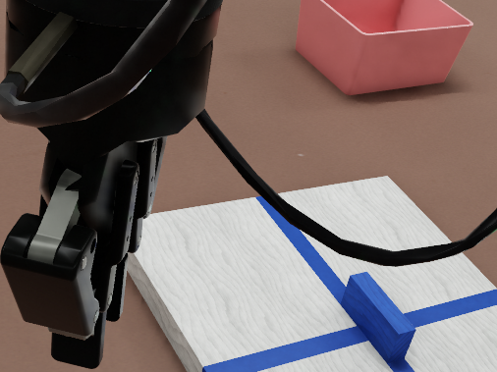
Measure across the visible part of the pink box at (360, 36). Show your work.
Physical size ≈ 17.4 cm
Edges: (295, 40), (469, 31)
Apparent size = √((469 − 295)² + (40 − 31)²) = 174 px
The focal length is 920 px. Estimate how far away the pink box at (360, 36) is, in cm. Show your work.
Depth = focal length × physical size / apparent size = 920 × 17.4 / 174 = 92.0 cm
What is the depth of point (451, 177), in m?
0.81
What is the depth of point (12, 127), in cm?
72.4
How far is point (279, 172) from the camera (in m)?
0.76
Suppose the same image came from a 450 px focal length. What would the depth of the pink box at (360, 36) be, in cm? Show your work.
Depth = focal length × physical size / apparent size = 450 × 17.4 / 174 = 45.0 cm
